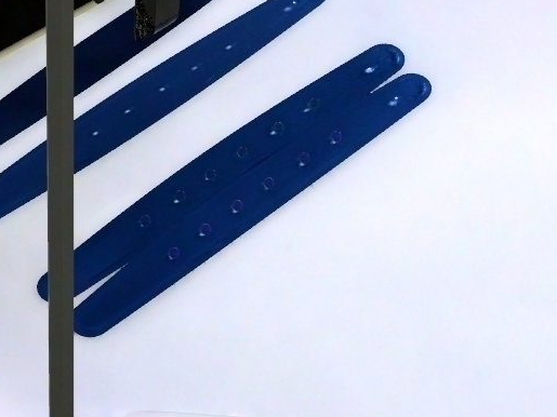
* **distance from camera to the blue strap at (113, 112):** 3.8m.
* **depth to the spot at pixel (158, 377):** 3.6m.
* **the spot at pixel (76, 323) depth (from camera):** 3.7m.
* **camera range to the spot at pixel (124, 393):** 3.6m.
